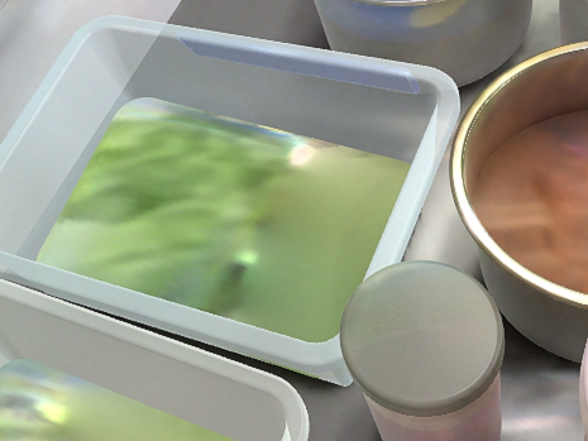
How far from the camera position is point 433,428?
1.117 ft

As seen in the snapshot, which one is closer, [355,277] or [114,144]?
[355,277]

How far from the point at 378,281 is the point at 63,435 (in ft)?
0.598

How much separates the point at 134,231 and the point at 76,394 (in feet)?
0.319

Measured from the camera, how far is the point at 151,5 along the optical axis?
0.922 m

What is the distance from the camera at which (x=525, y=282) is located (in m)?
0.356

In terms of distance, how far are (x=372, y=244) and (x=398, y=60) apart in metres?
0.122

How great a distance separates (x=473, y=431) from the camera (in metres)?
0.356

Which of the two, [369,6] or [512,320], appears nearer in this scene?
[512,320]

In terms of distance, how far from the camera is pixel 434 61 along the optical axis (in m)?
0.506

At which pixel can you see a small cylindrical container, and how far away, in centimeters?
[415, 359], 32.6 centimeters

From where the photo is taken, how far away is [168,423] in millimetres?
425

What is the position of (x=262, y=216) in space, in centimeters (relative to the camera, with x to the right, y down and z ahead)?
(-1.8, -0.2, 47.0)

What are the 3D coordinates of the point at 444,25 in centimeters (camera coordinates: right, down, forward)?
(8.6, -11.2, 48.0)

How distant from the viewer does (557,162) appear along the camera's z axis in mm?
435

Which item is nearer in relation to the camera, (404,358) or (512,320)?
(404,358)

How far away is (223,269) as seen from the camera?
46.0cm

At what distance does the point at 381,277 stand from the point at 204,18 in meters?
0.340
